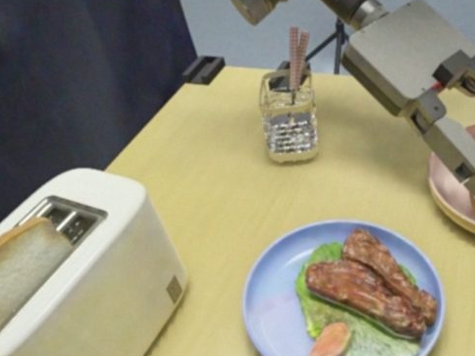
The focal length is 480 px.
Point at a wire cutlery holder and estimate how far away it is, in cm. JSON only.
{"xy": [296, 156], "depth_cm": 71.4}
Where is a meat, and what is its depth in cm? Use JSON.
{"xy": [360, 294], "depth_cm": 50.0}
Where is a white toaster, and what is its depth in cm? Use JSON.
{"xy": [111, 283], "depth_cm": 45.2}
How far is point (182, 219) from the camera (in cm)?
67.8
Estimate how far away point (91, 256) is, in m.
0.429
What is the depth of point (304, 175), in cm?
70.4
